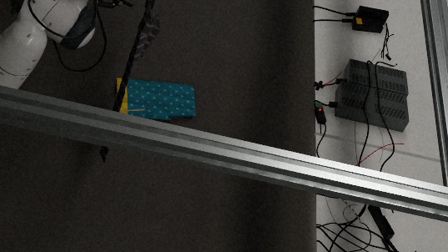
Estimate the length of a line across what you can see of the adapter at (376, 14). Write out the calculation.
Physical size ≈ 11.7 cm
Opposite edges: (357, 9), (387, 18)
Apparent size = √((387 − 357)² + (18 − 9)²) = 31 px
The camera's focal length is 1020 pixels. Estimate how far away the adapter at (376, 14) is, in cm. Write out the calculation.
Distance from the camera = focal length × physical size / apparent size = 1020 × 11.7 / 31 = 385.0 cm
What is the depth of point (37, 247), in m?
2.696
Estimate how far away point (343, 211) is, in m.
3.100
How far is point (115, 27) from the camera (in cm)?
335.8
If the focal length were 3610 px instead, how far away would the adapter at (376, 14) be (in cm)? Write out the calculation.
Distance from the camera = focal length × physical size / apparent size = 3610 × 11.7 / 31 = 1362.5 cm
